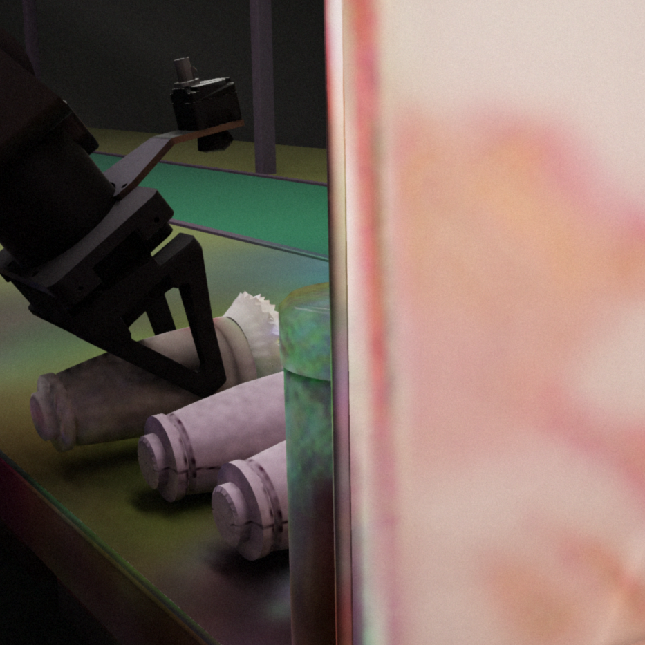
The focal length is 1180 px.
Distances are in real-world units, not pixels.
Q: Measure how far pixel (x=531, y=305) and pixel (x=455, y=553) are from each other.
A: 6.8 cm
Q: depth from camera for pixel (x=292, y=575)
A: 34.7 cm
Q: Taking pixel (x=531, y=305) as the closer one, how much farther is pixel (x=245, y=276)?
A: 75.8 cm
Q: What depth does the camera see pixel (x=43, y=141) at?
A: 51.1 cm
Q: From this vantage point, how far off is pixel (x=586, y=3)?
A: 30.0 cm
